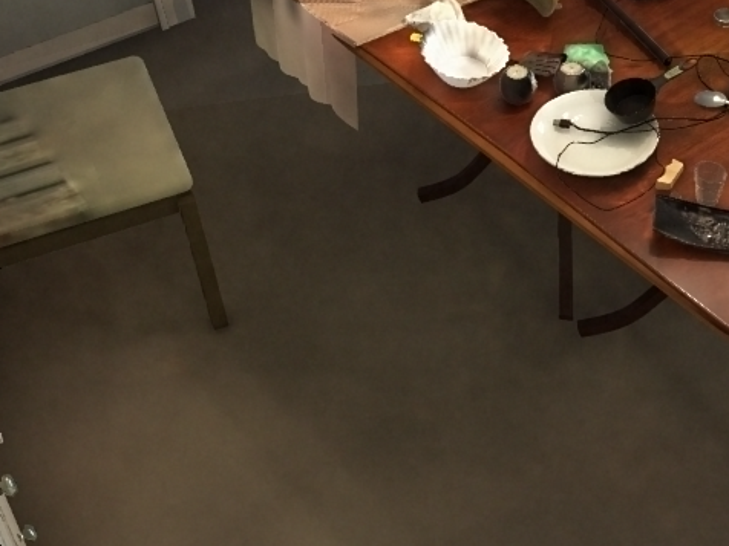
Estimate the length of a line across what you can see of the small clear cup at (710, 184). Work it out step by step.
True span ≈ 7.4 cm
Edge pixels: (710, 160), (710, 206)
Apparent span = 206 − 160 = 46 px
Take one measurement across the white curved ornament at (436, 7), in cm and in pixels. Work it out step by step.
True span ≈ 10.6 cm
Edge pixels: (404, 17), (457, 2)
Apparent span = √((457 − 404)² + (17 − 2)²) = 55 px
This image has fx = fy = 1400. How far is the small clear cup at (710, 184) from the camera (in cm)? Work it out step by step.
Distance = focal length × true span / apparent span = 1400 × 7.4 / 46 = 225.2 cm
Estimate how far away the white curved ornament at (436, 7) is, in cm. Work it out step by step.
Distance = focal length × true span / apparent span = 1400 × 10.6 / 55 = 269.8 cm
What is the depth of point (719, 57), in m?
2.557
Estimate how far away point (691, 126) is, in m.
2.411
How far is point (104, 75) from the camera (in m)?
3.152
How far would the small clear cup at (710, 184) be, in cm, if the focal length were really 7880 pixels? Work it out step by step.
Distance = focal length × true span / apparent span = 7880 × 7.4 / 46 = 1267.7 cm
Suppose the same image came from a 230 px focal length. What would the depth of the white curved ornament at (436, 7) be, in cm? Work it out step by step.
Distance = focal length × true span / apparent span = 230 × 10.6 / 55 = 44.3 cm
